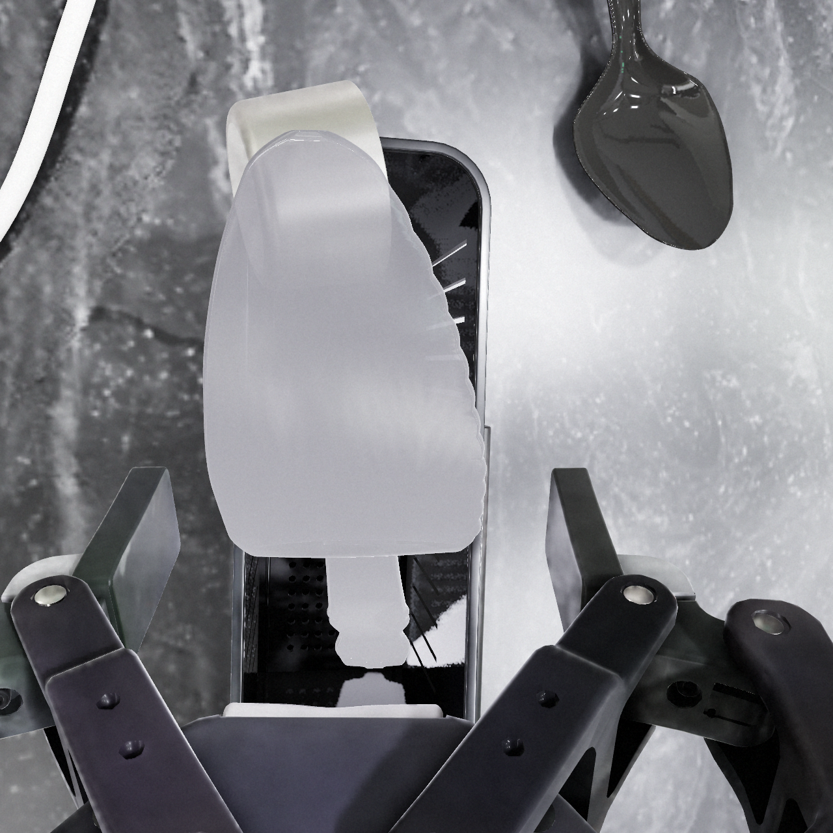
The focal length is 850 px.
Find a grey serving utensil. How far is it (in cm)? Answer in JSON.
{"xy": [333, 461], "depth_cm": 16.7}
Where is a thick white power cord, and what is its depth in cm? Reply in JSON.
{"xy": [20, 172], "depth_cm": 28.2}
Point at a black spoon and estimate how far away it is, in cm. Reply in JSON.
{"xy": [675, 164], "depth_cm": 32.1}
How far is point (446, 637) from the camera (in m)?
0.238
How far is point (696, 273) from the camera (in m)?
0.339
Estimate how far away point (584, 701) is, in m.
0.108
